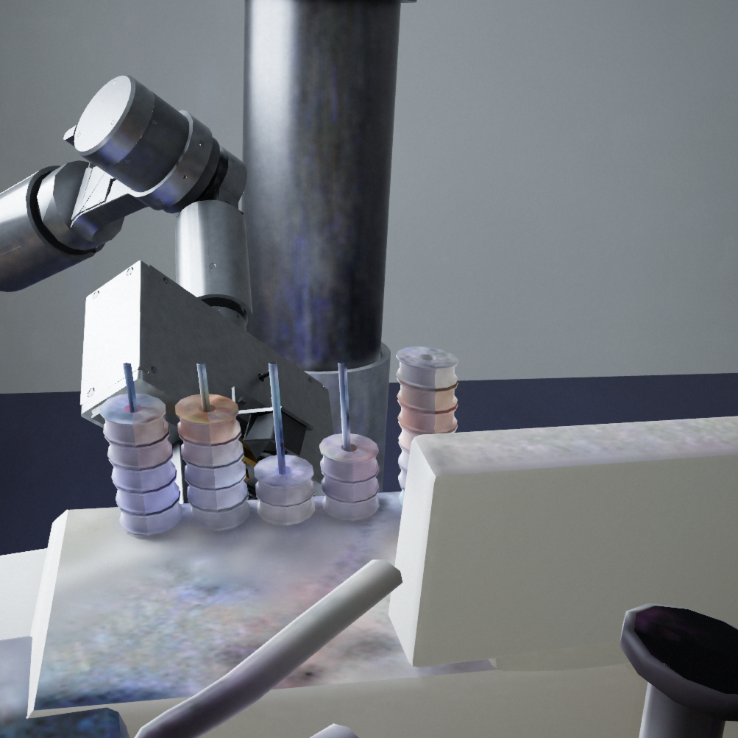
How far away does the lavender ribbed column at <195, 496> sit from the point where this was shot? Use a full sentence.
The camera depth at the lavender ribbed column at <195, 496> is 37.7 cm.
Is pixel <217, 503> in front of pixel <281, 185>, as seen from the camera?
yes
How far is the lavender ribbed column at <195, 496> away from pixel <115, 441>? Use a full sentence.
Taking depth into account, the lavender ribbed column at <195, 496> and pixel <115, 441> are 3.7 cm apart.
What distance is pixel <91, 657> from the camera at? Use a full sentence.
Seen from the camera, pixel <91, 657> lies at a depth of 31.2 cm.
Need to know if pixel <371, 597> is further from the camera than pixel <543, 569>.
no
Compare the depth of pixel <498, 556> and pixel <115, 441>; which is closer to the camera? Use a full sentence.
Looking at pixel <498, 556> and pixel <115, 441>, the camera sits closer to pixel <498, 556>.
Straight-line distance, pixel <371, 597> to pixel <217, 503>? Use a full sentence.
The vector from pixel <371, 597> to pixel <217, 503> has a length of 13.3 cm.
